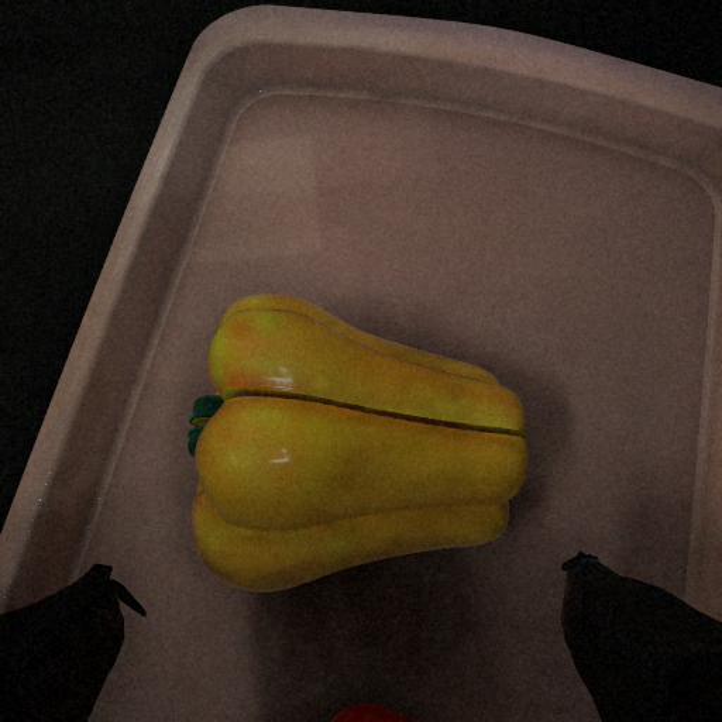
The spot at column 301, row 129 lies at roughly 0.177m from the camera.
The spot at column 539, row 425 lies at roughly 0.153m from the camera.
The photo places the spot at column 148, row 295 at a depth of 0.158m.
